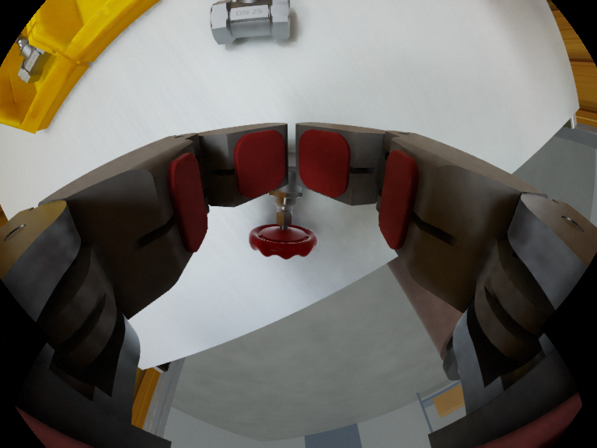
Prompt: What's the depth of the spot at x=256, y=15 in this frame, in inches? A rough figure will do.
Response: approx. 5 in

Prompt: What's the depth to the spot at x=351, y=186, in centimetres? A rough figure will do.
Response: approx. 10 cm

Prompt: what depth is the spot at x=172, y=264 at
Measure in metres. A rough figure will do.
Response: approx. 0.06 m

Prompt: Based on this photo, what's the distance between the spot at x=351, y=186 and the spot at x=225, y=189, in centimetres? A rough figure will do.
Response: approx. 6 cm

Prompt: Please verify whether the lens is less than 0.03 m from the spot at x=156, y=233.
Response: nope

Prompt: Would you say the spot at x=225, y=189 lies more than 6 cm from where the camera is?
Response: yep

